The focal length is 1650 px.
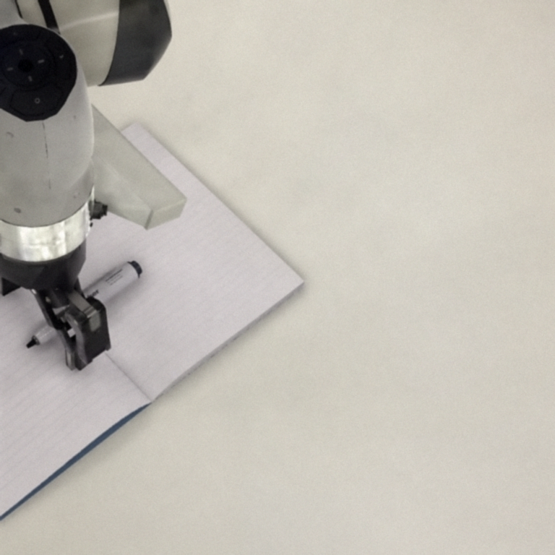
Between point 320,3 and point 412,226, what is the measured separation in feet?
0.88

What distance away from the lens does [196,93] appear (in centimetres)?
154.3

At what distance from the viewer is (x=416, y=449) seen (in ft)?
4.49

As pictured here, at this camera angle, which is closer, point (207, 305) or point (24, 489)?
point (24, 489)

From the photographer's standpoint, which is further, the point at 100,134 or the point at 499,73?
the point at 499,73

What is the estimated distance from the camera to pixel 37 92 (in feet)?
3.58

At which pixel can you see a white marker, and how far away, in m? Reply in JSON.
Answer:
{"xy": [121, 277], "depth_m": 1.399}

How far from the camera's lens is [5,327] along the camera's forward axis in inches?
54.32

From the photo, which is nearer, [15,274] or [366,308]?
[15,274]

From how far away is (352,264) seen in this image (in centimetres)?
145.7

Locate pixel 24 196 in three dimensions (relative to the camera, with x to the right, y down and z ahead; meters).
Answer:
(-0.177, -0.057, 1.156)

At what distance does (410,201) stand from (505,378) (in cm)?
19.4

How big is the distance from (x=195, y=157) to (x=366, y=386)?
0.28m

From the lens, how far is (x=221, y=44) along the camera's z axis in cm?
157.7

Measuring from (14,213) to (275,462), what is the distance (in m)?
0.32

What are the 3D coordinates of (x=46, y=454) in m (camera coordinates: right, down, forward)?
(-0.186, 0.143, 1.326)

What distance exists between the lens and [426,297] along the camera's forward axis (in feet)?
4.74

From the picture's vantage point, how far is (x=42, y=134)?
1102mm
